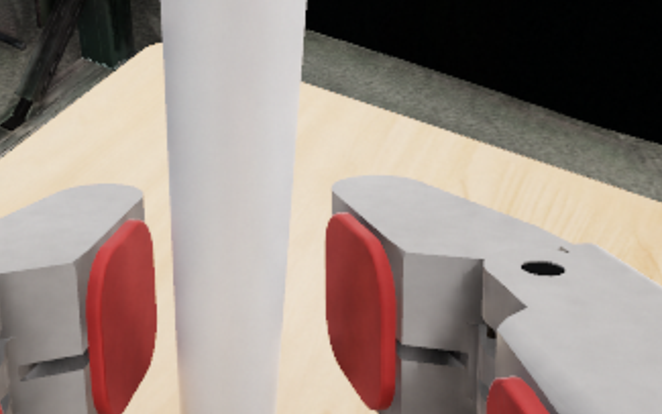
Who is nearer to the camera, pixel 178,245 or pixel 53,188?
Pixel 178,245
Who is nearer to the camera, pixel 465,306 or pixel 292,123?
Pixel 292,123
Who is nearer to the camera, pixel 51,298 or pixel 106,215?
Pixel 51,298
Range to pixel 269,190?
~114 millimeters
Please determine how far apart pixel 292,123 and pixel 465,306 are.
~42 millimeters
